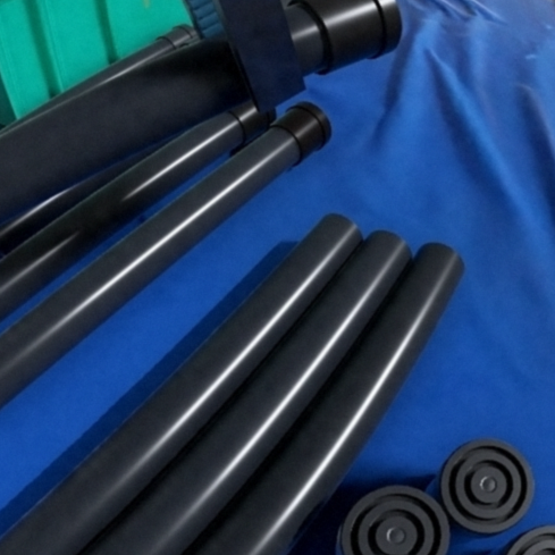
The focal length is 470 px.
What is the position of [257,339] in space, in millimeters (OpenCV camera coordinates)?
(-8, 24, 177)

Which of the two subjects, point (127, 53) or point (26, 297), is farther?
point (127, 53)

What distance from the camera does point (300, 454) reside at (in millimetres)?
146

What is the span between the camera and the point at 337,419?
153 mm

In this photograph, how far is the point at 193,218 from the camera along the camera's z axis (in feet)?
0.727

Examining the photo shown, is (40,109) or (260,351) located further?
(40,109)

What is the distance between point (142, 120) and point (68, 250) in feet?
0.376

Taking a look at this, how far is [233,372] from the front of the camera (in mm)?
169

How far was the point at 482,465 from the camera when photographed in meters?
0.136

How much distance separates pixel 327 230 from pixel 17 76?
0.857ft

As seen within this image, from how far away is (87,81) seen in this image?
0.322 m

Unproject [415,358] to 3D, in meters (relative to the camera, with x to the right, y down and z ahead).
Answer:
(0.053, 0.032, 0.176)

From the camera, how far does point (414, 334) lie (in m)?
0.177

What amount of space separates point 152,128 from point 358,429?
117 mm

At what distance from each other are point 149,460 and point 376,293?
0.357 feet

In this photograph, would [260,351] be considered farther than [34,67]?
No

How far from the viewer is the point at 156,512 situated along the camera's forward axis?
0.434ft

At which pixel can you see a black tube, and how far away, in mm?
(3, 293), 195 mm

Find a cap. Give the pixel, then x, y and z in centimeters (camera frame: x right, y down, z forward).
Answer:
[381,532], at (3.1, 7.5, 12.3)
